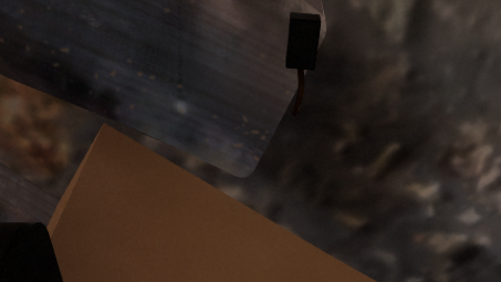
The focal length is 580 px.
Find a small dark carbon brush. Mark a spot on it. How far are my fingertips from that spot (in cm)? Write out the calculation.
Where the fingertips would meet: at (327, 246), depth ≈ 9.2 cm
Small dark carbon brush: at (308, 48), depth ≈ 15.4 cm
Ahead = object depth - fingertip depth = 15.4 - 9.2 = 6.2 cm
Right of the fingertips ≈ 0.0 cm
Down from the fingertips ≈ -4.6 cm
Distance = √(ahead² + right² + down²) = √(6.2² + 0.0² + (-4.6)²) = 7.7 cm
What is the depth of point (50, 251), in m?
0.085
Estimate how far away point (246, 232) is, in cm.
19.5
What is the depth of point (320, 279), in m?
0.204
